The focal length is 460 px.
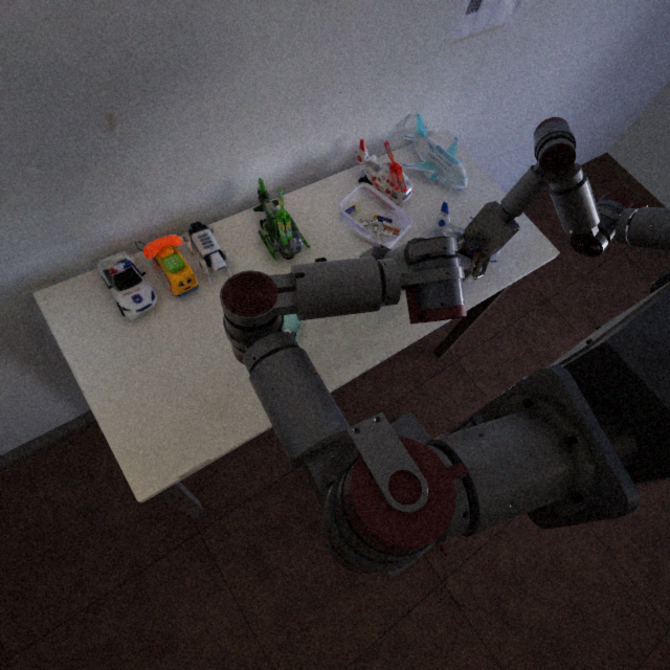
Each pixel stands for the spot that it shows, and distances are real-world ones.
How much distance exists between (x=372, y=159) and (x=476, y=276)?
0.44 meters

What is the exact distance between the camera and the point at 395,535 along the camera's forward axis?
37.3 cm

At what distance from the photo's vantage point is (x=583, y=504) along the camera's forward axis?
483mm

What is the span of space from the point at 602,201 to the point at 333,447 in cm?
88.1

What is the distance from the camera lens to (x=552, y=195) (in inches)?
37.16

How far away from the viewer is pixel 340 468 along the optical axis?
0.49 metres

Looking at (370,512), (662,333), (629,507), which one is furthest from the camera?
(662,333)

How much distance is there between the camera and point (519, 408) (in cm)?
54.5

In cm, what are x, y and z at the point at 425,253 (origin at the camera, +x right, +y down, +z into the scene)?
(11.7, -10.5, 59.9)

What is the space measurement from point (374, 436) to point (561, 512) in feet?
0.86

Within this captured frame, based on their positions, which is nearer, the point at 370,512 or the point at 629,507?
the point at 370,512

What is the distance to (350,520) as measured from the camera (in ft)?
1.31

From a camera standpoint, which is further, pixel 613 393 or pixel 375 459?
pixel 613 393

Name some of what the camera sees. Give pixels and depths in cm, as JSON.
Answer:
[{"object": "white police car", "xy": [140, 296], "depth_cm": 98.0}, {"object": "clear plastic box", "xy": [370, 200], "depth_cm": 123.1}, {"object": "light blue toy airplane", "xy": [441, 165], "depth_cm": 127.5}, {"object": "green toy helicopter", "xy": [277, 230], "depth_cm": 106.2}, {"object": "white robot dog", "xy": [221, 259], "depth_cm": 102.5}]

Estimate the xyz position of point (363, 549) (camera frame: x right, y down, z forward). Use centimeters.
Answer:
(2.5, 18.7, 40.5)

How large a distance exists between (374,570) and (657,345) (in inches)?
15.14

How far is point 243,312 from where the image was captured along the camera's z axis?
1.842 ft

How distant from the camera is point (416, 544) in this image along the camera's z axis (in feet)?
1.22
